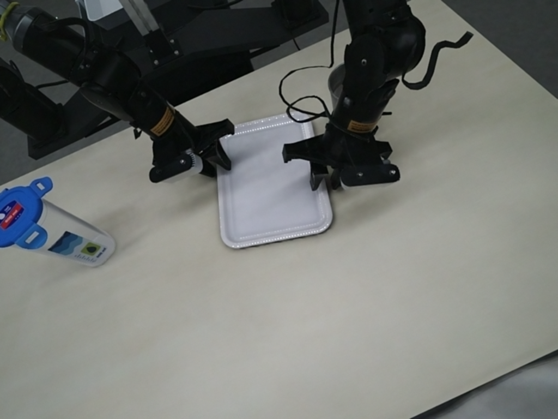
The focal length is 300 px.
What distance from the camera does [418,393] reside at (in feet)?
1.29

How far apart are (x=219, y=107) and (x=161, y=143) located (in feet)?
0.79

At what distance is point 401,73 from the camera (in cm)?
31.9

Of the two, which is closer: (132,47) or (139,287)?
(139,287)

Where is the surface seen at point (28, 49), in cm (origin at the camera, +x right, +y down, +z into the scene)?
(-28.1, -17.9, 33.7)

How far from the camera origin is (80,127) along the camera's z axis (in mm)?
648

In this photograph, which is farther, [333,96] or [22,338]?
[22,338]

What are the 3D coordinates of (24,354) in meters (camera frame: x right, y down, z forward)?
(-0.428, 0.243, 0.506)

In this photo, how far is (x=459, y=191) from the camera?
1.604 feet

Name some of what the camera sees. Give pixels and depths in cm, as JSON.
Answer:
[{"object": "blue lid", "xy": [13, 209], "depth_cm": 40.7}]

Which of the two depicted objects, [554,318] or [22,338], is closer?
[554,318]

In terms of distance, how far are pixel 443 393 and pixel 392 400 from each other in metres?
0.07

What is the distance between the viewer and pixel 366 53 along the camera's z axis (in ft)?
0.98

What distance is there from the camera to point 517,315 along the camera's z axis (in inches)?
16.10

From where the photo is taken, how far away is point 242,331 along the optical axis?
0.46 meters

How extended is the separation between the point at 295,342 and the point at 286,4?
2.059 ft

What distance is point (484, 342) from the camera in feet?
1.32

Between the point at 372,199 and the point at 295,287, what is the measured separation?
196 mm
